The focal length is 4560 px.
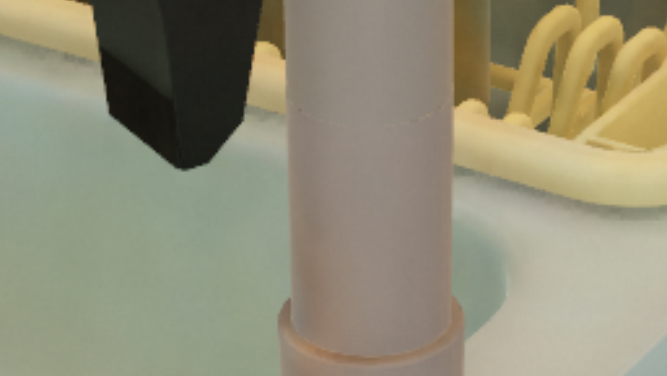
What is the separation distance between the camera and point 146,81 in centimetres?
66.2

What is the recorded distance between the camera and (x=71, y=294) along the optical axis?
2.440 feet

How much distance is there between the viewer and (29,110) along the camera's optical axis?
0.73m

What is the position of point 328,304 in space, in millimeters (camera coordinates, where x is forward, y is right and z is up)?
(524, -1, -13)

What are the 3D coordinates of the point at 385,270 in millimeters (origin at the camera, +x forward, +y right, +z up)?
(521, 6, -9)

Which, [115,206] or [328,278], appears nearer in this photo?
[328,278]

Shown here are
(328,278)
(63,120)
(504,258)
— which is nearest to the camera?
(328,278)

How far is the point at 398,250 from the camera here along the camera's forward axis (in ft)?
1.71

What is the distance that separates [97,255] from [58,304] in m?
0.01

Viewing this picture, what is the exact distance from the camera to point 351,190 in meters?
0.52

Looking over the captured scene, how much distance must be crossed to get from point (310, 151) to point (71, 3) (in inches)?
9.11

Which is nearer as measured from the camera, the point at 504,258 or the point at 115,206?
the point at 504,258

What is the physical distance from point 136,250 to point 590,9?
0.13 metres

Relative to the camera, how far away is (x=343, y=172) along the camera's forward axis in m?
0.52

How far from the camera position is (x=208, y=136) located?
66.3 cm

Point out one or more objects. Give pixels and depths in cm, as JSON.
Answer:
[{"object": "faucet spout", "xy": [333, 333], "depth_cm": 52.6}]

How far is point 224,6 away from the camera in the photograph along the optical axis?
2.144 feet

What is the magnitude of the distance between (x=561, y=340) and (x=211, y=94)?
2.44 inches
